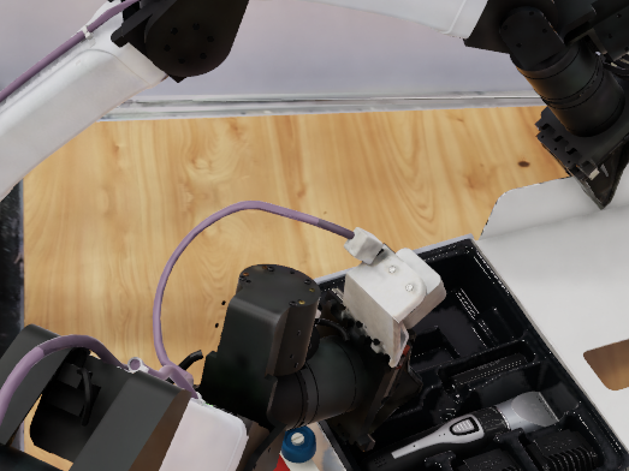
Q1. What's the range from the camera to the guide comb at x=475, y=470 in meters?
A1. 1.14

Q2. the depth at point x=90, y=182 in meters?
A2. 1.41

Q3. Camera distance of point x=482, y=77 in meters?
A3. 1.60

